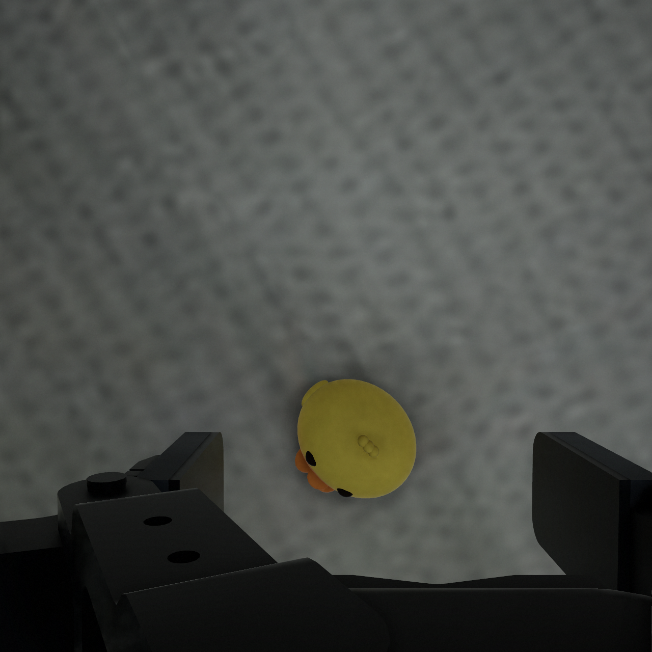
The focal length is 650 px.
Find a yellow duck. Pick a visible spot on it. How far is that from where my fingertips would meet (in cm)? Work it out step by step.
Where the fingertips would meet: at (379, 484), depth ≈ 12.9 cm
Yellow duck: at (340, 429), depth ≈ 16.2 cm
Ahead = object depth − fingertip depth = 16.2 − 12.9 = 3.3 cm
Right of the fingertips ≈ -0.7 cm
Down from the fingertips ≈ -0.6 cm
Total distance = √(ahead² + right² + down²) = √(3.3² + (-0.7)² + (-0.6)²) = 3.4 cm
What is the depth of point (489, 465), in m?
0.198
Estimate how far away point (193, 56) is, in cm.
19.2
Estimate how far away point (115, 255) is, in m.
0.195
